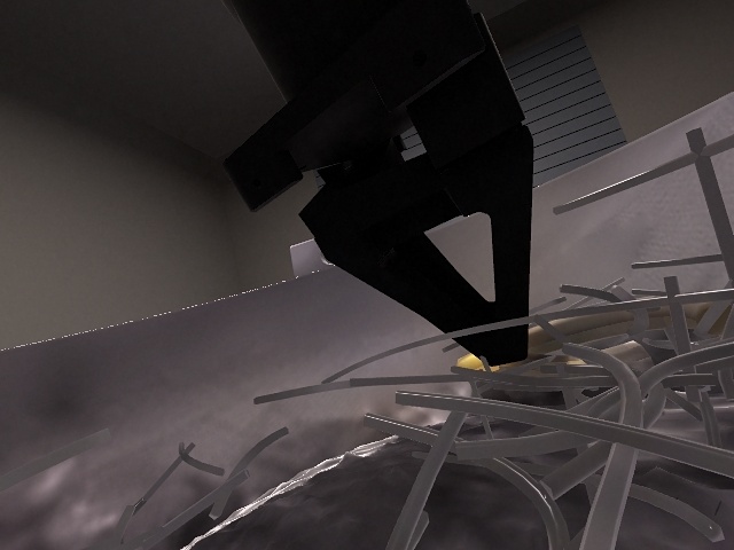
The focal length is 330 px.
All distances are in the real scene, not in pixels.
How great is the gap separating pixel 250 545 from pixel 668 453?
0.314 ft

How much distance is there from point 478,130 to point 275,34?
62mm

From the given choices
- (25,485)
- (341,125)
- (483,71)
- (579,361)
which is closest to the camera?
(483,71)

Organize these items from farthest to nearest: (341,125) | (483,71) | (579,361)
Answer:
(579,361) → (341,125) → (483,71)

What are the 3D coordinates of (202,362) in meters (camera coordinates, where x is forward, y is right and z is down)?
(0.183, -0.092, 0.049)

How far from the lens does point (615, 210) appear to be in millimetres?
135

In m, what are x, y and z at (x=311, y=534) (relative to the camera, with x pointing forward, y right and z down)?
(0.079, -0.013, 0.062)

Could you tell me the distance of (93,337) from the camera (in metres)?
0.172

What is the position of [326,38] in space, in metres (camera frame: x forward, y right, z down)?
(0.082, -0.010, -0.059)

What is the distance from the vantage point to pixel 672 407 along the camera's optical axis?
101 mm

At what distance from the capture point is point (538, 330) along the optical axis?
0.439 ft

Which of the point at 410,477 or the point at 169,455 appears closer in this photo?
the point at 410,477

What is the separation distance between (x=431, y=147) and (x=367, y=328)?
134mm

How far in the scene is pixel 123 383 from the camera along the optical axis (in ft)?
0.545

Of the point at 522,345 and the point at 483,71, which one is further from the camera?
the point at 522,345

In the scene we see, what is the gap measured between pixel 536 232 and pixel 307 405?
0.147m

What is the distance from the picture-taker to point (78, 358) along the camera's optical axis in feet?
0.539

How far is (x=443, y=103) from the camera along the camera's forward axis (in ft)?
0.220

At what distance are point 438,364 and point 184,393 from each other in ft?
0.441

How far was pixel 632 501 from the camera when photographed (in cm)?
6.0

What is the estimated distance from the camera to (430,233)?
195 millimetres

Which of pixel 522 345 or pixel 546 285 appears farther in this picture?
pixel 546 285

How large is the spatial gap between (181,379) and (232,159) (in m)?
0.144
